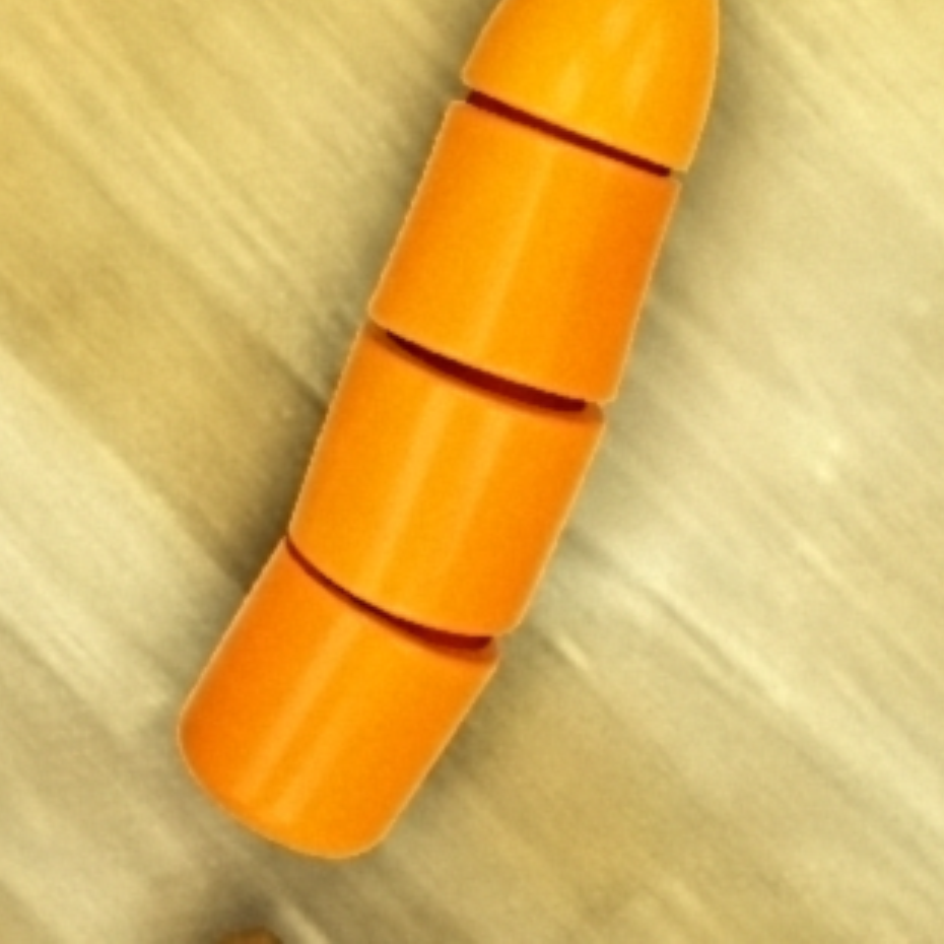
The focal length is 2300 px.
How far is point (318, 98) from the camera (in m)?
0.319
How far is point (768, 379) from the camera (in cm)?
32.8
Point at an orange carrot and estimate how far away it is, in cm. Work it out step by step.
Location: (403, 513)
Edges: (317, 443), (559, 533)
Span in the image = √((559 - 317)² + (533 - 443)²) = 258 px
True span ≈ 3.4 cm
Depth = focal length × true span / span in the image = 2300 × 3.4 / 258 = 30.3 cm
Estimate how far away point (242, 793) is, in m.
0.299
